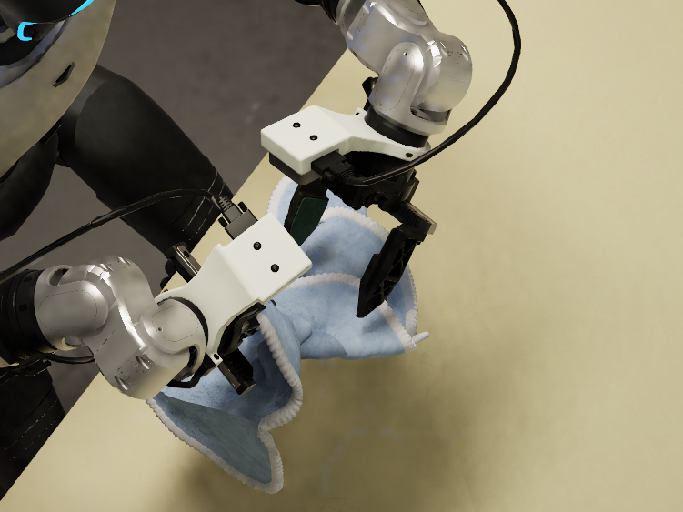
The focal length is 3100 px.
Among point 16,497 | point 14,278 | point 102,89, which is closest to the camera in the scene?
point 14,278

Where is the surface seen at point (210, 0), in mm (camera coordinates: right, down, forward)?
(-151, -295, 3580)

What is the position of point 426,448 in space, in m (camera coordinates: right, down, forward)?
(0.070, 0.160, 2.571)

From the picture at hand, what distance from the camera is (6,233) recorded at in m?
2.759

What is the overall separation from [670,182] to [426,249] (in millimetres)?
219

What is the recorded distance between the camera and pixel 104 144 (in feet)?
9.173

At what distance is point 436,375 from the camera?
2595 millimetres

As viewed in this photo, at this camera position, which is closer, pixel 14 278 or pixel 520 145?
pixel 14 278

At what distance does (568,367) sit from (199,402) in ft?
1.243

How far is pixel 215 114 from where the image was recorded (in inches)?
138.89

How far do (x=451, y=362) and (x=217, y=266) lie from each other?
1.535 ft

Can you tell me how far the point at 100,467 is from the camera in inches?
100.85

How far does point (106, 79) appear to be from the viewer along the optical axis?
279.3cm

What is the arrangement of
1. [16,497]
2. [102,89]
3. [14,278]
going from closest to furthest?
[14,278] → [16,497] → [102,89]

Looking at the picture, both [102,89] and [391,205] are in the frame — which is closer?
[391,205]

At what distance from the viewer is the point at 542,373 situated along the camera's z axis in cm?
259.7

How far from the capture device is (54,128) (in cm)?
251.1

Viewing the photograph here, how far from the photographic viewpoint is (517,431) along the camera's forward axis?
2.578m

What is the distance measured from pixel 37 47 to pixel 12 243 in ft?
3.567

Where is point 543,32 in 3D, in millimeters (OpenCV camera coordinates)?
(177, -196, 2713)

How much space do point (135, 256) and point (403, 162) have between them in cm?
123.5

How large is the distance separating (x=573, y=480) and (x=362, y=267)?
305 mm

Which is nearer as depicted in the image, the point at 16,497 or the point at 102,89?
the point at 16,497
